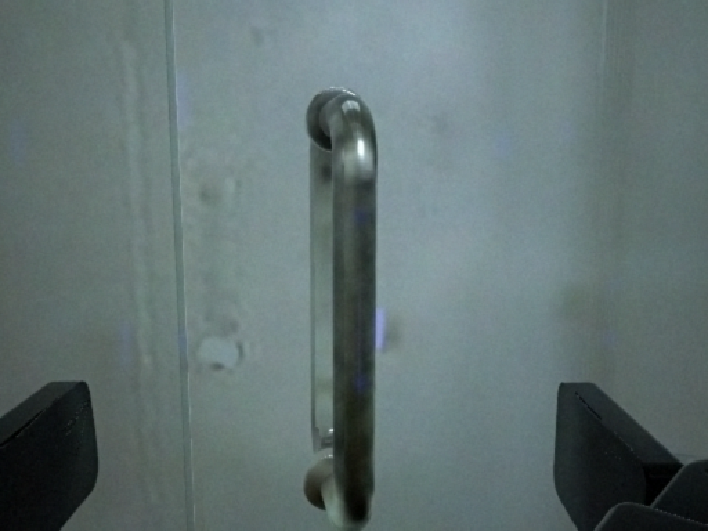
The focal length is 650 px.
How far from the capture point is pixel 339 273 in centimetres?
30.0

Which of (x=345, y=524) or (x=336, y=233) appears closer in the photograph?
(x=336, y=233)

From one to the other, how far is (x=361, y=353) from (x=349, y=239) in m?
0.054

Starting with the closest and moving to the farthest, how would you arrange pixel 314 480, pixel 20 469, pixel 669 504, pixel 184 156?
pixel 669 504, pixel 20 469, pixel 314 480, pixel 184 156

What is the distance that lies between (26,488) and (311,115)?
0.264 meters

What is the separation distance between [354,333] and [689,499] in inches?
9.22

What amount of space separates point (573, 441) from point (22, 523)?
0.289 ft

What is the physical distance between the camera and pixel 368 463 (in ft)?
1.030

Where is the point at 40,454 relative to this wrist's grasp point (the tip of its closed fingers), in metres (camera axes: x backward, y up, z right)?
(0.034, 0.000, -0.043)

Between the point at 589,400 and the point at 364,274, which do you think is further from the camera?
the point at 364,274

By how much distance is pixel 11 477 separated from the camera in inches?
3.63

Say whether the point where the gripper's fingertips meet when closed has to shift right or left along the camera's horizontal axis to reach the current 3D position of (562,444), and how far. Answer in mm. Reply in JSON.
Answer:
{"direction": "right", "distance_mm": 44}

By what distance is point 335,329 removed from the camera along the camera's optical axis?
0.307m

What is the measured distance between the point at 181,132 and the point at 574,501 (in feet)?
3.370

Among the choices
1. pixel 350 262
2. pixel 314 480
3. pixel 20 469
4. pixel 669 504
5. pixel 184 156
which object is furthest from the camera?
pixel 184 156

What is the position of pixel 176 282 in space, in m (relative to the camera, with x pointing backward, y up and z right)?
(-0.337, -0.009, -0.092)

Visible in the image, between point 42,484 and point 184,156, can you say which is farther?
point 184,156

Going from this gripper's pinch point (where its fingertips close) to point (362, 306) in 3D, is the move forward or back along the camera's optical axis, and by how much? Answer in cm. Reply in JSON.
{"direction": "forward", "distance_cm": 16.6}

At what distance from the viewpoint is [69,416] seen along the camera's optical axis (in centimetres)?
11.2

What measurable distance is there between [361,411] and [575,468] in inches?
8.03

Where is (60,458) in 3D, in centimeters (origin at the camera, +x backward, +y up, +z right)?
(-10.7, -3.2, -4.9)

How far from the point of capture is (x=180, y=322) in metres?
0.339

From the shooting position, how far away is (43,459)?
0.334ft

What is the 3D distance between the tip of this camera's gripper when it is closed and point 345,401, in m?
0.176

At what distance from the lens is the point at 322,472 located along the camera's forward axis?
0.365 m

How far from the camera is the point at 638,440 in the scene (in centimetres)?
9.2

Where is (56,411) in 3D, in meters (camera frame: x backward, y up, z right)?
(-0.106, -0.024, -0.049)
